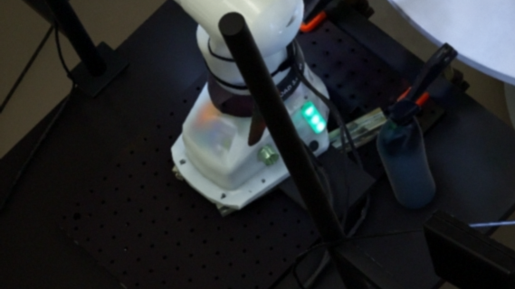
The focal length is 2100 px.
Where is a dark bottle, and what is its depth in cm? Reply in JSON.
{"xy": [416, 191], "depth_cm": 267.4}
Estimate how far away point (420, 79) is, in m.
2.761
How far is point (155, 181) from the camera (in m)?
2.811
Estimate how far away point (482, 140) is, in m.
2.741
